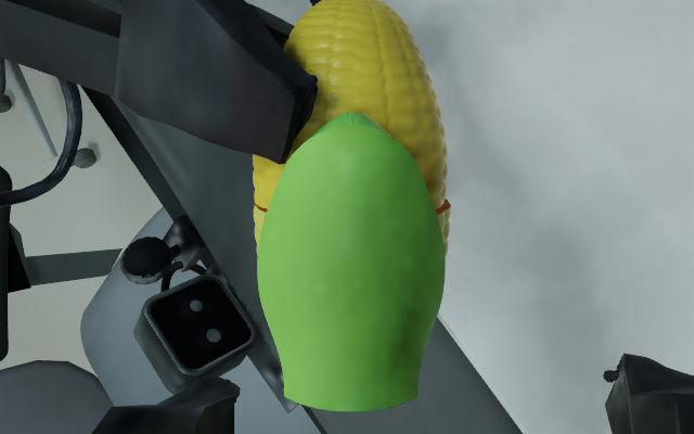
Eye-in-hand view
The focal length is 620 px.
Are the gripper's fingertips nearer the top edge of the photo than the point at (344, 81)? no
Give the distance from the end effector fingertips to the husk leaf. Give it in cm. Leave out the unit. 2.7
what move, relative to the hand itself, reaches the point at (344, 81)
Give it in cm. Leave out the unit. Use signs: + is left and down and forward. 1.1, -3.7, 3.4
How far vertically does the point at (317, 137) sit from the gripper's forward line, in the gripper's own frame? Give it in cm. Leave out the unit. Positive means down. -3.0
